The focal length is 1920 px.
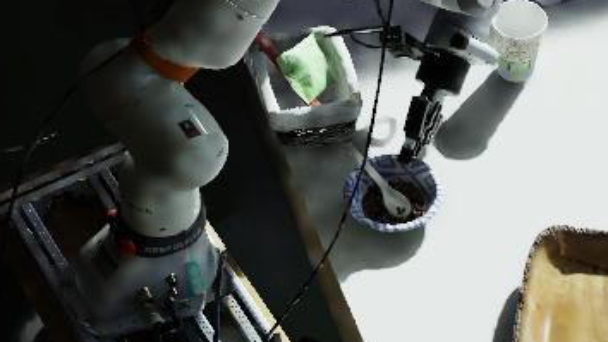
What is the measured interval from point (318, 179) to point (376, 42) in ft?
1.012

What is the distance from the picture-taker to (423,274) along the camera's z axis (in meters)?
2.830

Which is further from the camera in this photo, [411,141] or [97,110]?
[411,141]

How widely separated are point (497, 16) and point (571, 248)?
0.432 metres

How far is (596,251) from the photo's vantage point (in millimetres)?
2806

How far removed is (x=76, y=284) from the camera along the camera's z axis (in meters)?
2.757

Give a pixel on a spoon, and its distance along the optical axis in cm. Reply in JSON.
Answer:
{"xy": [392, 198], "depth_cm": 291.0}

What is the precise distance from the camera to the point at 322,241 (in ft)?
9.435

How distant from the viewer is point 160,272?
268.1 cm

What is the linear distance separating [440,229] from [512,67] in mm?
324

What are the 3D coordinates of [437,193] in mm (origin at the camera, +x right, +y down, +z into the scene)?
(200, 34, 2882)

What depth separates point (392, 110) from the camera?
304.3 centimetres

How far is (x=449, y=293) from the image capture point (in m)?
2.806

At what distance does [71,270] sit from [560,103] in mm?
829

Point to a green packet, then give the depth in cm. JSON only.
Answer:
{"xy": [301, 67], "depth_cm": 298.6}

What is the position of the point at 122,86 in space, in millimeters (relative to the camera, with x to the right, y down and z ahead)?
(-236, -110, 2498)

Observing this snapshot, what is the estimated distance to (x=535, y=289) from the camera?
108.68 inches

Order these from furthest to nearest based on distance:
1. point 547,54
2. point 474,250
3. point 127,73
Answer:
point 547,54 > point 474,250 > point 127,73

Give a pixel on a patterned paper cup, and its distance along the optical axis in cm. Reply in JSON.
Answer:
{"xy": [516, 24], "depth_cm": 306.6}

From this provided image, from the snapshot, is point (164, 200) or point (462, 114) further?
point (462, 114)
